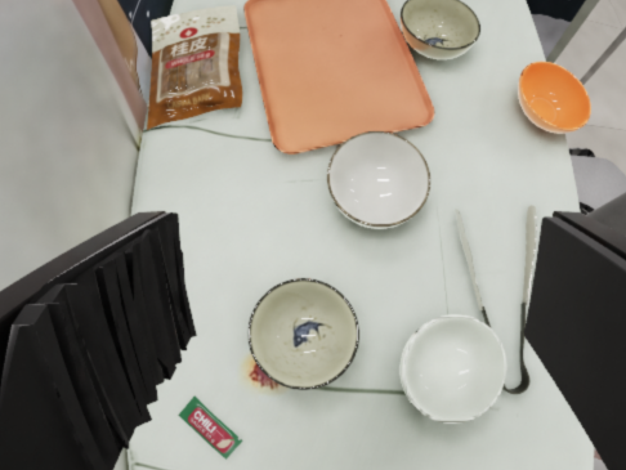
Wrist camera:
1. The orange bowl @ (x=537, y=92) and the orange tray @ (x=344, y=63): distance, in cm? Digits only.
28.7
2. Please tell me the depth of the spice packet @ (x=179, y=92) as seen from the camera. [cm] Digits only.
54.5
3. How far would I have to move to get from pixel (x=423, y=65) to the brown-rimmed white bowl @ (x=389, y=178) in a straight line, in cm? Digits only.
19.6
